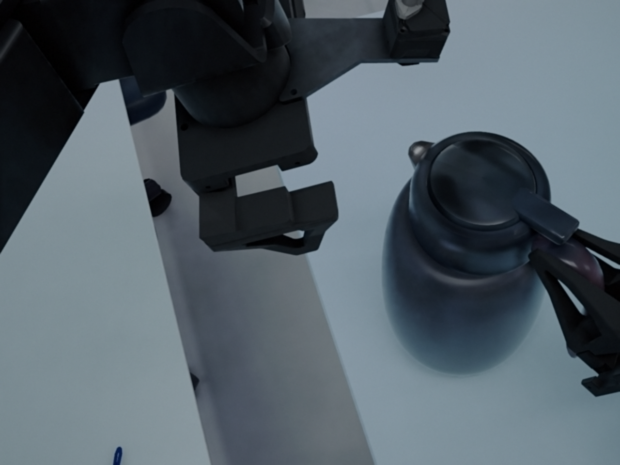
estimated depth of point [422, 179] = 63 centimetres
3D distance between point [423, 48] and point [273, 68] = 7 centimetres
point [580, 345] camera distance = 63 centimetres
